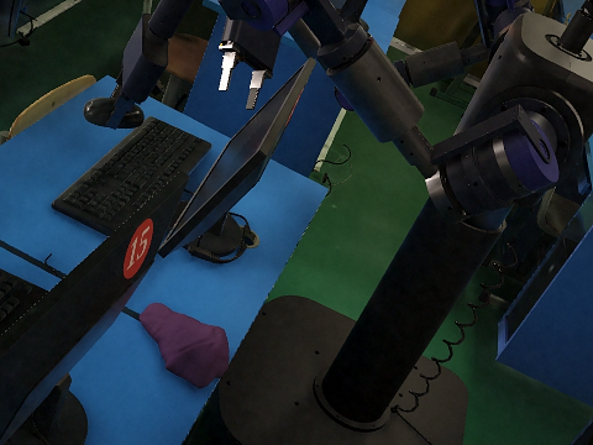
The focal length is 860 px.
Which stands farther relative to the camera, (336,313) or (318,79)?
(318,79)

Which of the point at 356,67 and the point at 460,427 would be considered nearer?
the point at 356,67

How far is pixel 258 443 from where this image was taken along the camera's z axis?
70.48 inches

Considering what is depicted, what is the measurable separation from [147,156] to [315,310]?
0.665 metres

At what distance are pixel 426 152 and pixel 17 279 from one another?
67.4cm

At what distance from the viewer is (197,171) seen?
73.63 inches

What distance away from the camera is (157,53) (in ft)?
4.708

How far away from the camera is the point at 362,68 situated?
1.109 metres

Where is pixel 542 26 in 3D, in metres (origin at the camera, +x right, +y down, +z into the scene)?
(0.447, -0.356, 1.565)

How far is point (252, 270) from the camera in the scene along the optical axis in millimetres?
1664

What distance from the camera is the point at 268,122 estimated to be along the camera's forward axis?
1.521 meters

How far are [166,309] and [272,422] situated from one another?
1.735ft

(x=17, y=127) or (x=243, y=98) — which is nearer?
(x=17, y=127)

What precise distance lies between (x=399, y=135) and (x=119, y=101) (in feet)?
1.875

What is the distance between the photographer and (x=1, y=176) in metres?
1.593

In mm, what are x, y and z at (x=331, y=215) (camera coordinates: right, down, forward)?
(142, -27, 3461)

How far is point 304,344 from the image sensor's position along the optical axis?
209.9 cm
